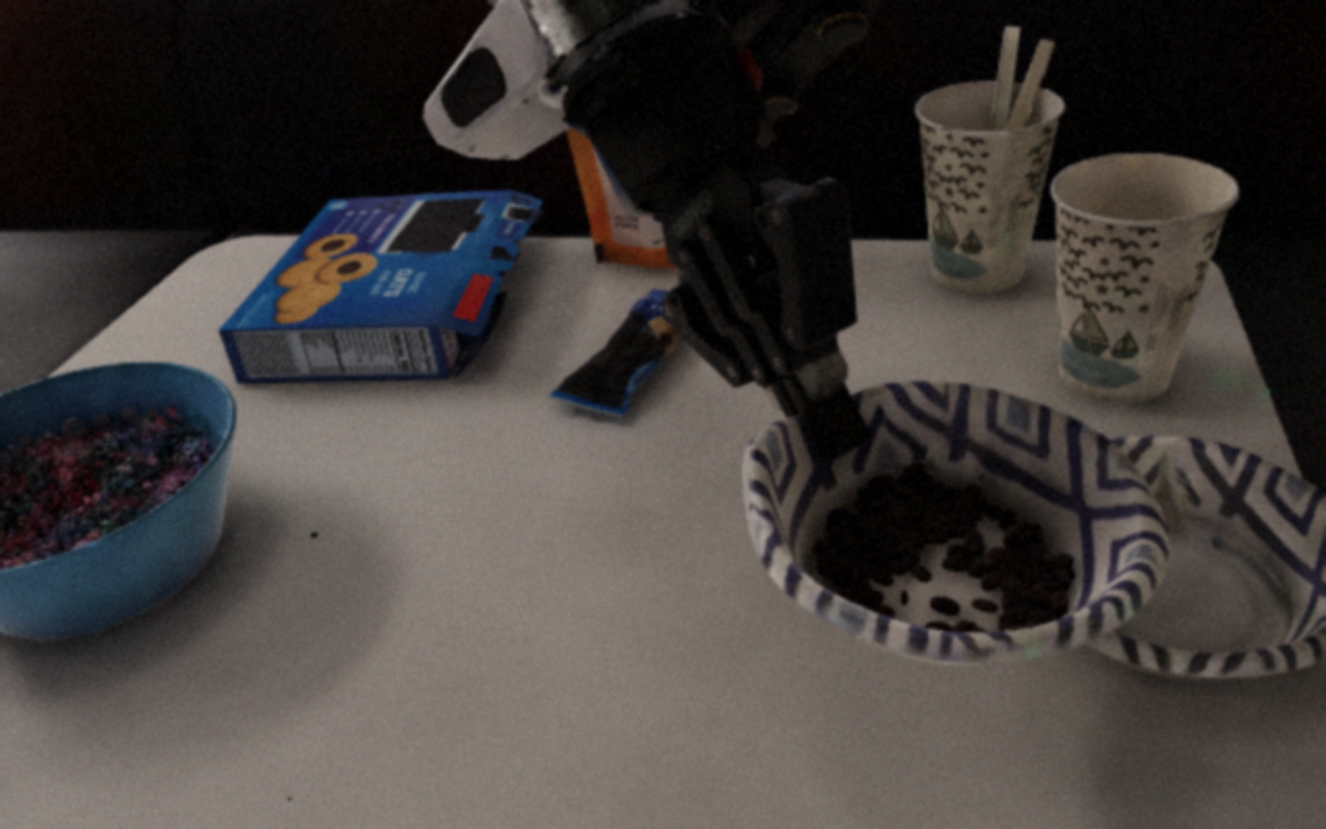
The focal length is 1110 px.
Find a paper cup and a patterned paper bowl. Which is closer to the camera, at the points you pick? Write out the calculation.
Paper cup: at (1161, 264), depth ≈ 54.8 cm
Patterned paper bowl: at (918, 419), depth ≈ 45.3 cm
Depths: 45.3 < 54.8
Answer: patterned paper bowl
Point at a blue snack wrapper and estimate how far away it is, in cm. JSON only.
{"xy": [641, 347], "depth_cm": 67.5}
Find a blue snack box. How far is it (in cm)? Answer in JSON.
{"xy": [384, 262], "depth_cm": 74.7}
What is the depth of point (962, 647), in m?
0.340
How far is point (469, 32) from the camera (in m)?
1.350
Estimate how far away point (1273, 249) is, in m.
1.217
